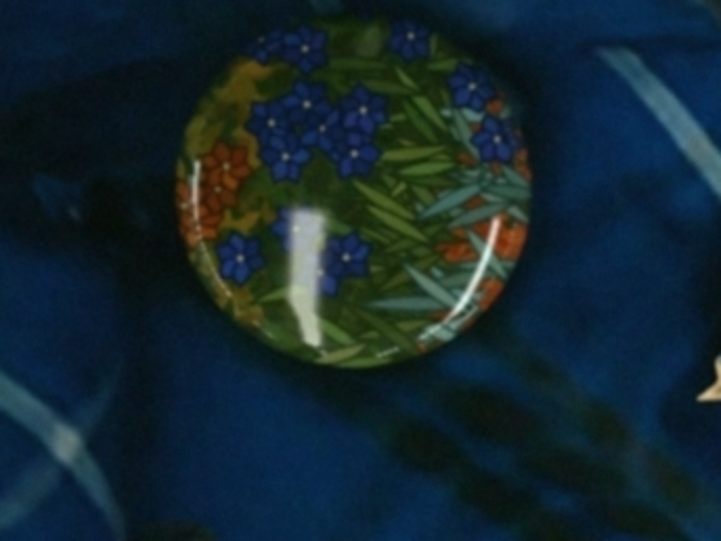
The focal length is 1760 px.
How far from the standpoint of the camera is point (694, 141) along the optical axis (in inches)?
8.94

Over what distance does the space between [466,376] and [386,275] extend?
0.020 meters

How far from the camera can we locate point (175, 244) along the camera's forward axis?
0.760 feet

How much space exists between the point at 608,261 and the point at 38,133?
75 mm

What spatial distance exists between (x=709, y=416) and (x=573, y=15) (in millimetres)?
54

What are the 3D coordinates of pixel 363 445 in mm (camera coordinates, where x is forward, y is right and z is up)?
(222, 0, -22)

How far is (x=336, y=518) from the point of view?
0.726ft

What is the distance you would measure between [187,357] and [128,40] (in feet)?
0.145

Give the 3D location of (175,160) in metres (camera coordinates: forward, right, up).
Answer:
(0.237, -0.025, 0.015)

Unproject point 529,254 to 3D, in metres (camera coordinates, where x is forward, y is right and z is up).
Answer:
(0.224, 0.022, 0.002)

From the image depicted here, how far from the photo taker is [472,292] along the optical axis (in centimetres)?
21.4

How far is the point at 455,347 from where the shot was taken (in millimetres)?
224

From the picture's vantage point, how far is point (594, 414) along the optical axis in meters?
0.218

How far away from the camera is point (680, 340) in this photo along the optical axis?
22.2 centimetres

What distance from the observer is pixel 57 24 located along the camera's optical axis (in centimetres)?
22.9

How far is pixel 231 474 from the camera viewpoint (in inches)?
8.65
